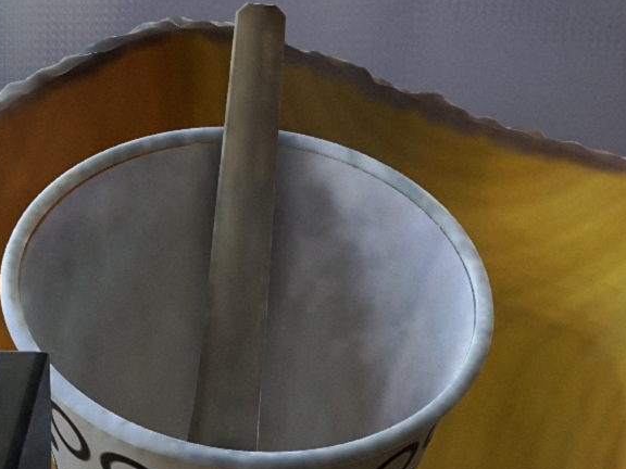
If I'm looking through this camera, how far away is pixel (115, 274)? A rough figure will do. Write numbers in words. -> Twenty-six centimetres
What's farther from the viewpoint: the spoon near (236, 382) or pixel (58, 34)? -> Pixel (58, 34)
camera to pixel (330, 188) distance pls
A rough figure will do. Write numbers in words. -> Twenty-six centimetres
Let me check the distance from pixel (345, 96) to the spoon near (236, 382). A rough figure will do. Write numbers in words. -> Seventeen centimetres
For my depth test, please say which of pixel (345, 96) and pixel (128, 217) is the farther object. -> Pixel (345, 96)
